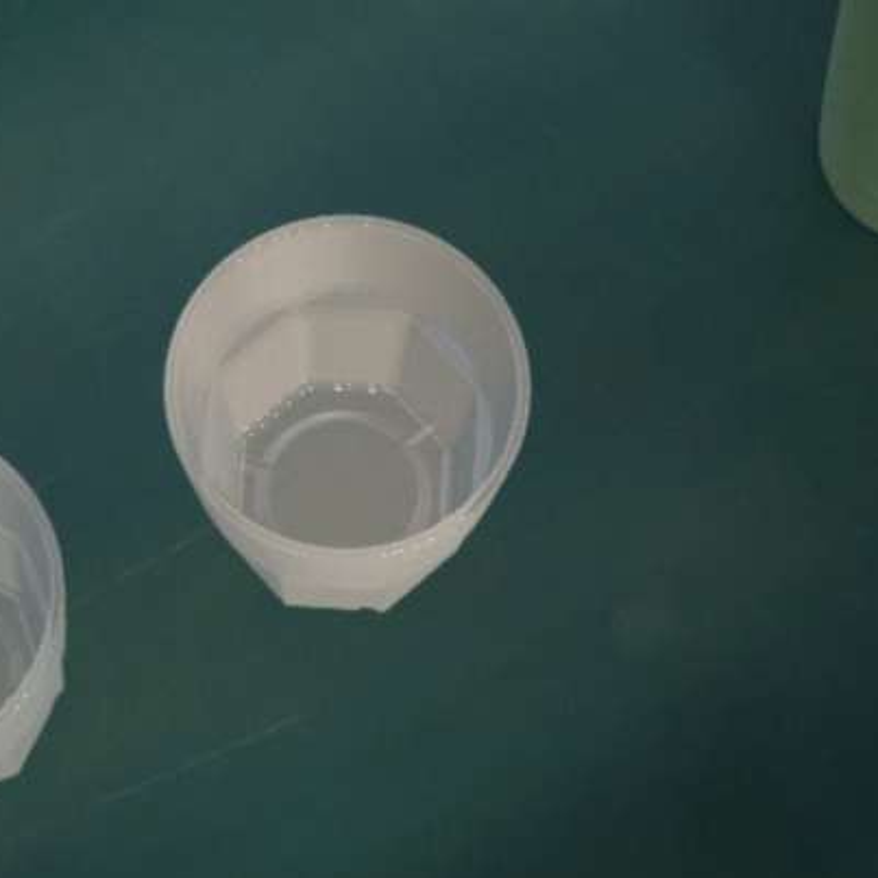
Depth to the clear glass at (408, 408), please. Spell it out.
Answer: Sixty-six centimetres.
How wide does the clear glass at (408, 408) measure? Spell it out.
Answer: Nine centimetres.
